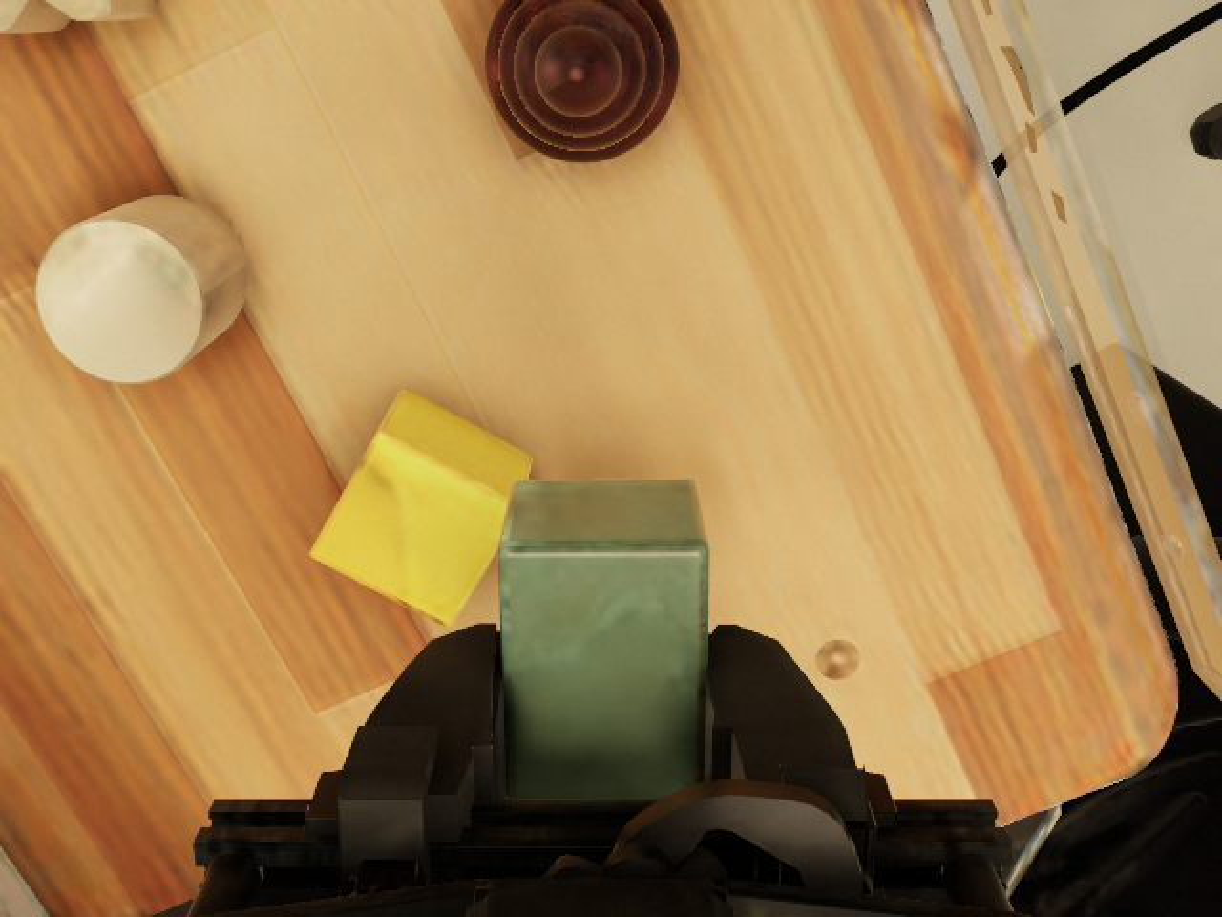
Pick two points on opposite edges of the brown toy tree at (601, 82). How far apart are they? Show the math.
Real size ≈ 3.3 cm
Endpoints: (487, 82), (677, 82)
Size in pixels = 677 - 487 = 190 px
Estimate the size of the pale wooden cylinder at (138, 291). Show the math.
Real size ≈ 3.9 cm
Endpoints: (48, 337), (238, 241)
Size in pixels = sqrt((238 - 48)^2 + (337 - 241)^2) = 213 px
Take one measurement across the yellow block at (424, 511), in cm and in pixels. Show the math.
Real size ≈ 3.8 cm
Endpoints: (380, 593), (473, 424)
Size in pixels = sqrt((473 - 380)^2 + (593 - 424)^2) = 193 px
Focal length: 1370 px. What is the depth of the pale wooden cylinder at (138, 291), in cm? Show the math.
Distance = focal length * real size / size in pixels = 1370 * 3.9 / 213 = 25.1 cm
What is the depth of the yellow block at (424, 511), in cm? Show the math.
Distance = focal length * real size / size in pixels = 1370 * 3.8 / 193 = 27.0 cm
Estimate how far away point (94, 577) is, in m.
0.279
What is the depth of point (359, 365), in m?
0.266
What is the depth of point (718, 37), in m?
0.247
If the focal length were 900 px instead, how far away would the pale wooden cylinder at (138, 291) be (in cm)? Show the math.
Distance = focal length * real size / size in pixels = 900 * 3.9 / 213 = 16.5 cm
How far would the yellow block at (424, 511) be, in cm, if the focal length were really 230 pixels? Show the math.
Distance = focal length * real size / size in pixels = 230 * 3.8 / 193 = 4.5 cm
